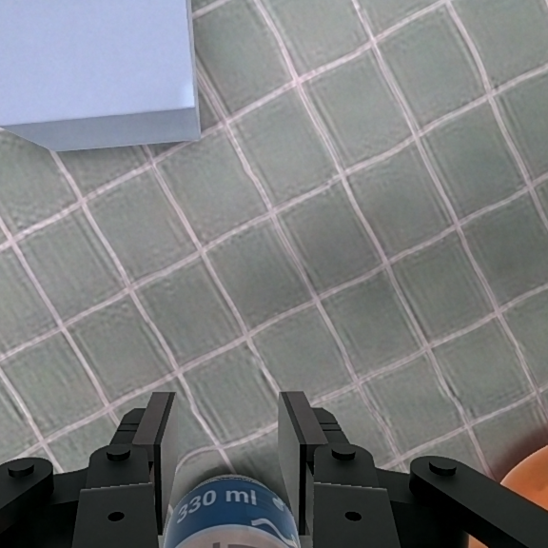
claw alignment to pixel (x=263, y=52): 1.7 centimeters to the right, 13.3 centimeters up
EE-frame delta to pixel (x=475, y=92): 11.6 centimeters to the right, 11.6 centimeters up, 11.3 centimeters forward
tool tip to pixel (x=445, y=373): 15.6 centimeters
axial distance tip to pixel (x=263, y=52): 11.0 centimeters
